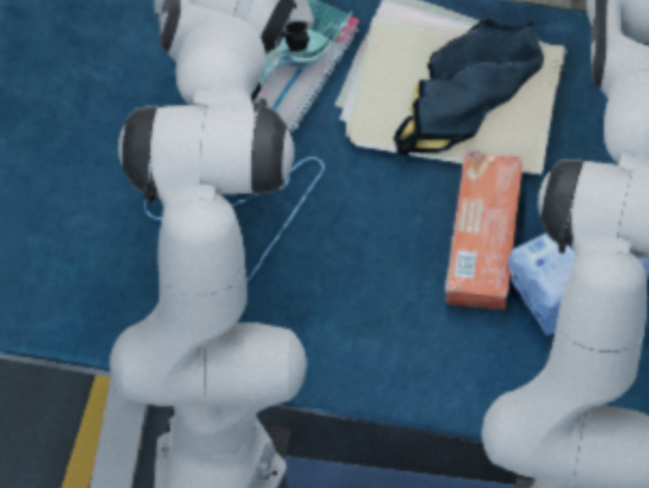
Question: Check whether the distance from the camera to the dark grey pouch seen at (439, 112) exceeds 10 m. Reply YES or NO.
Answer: NO

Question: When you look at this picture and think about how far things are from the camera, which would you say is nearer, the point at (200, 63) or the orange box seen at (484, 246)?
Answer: The point at (200, 63) is closer.

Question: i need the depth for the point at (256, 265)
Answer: I'd estimate 4.40 m.

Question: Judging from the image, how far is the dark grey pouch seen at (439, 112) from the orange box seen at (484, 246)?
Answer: About 0.22 m apart.

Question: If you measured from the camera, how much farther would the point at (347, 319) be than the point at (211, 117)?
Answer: Roughly 0.62 m.

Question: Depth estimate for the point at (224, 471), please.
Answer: Depth: 4.13 m.

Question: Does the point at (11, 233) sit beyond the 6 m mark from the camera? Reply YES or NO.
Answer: NO

